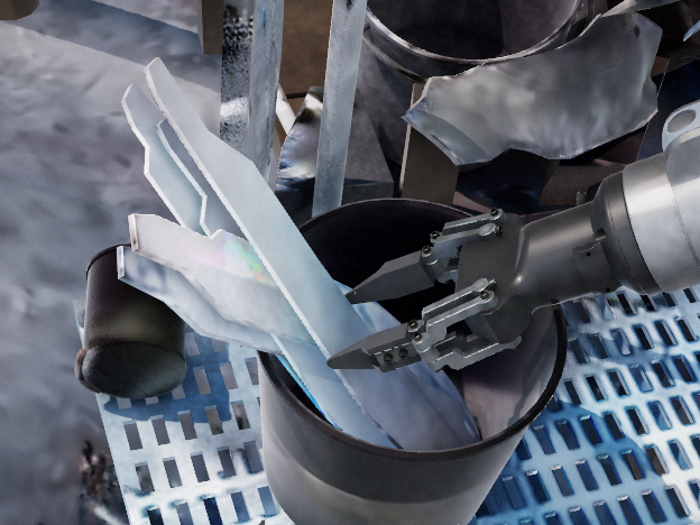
Can you tell how far the blue metal grate seen at <650, 395> is from the camera? Round it. Don't use digits. -> Ninety-eight centimetres
The point at <477, 235> or the point at <221, 418>: which one is nearer the camera? -> The point at <477, 235>
So how far away from us is the curved grey metal scrap seen at <602, 82> in this picture? Round it. Don't use digits. -> One hundred three centimetres
